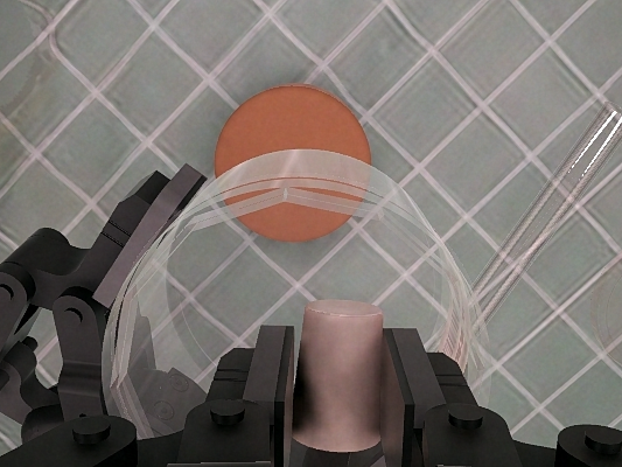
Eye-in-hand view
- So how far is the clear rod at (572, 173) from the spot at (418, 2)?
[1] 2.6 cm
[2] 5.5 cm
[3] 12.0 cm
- [3] 12.0 cm
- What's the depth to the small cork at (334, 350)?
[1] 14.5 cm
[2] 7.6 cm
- [1] 14.5 cm
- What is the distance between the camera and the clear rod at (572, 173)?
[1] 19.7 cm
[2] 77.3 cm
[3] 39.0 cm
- [3] 39.0 cm
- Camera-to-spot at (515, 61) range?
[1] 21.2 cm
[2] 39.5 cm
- [2] 39.5 cm
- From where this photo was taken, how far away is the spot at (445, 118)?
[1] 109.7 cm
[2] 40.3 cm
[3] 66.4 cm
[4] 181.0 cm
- [2] 40.3 cm
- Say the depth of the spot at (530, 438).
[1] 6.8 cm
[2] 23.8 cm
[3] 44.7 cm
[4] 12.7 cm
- [3] 44.7 cm
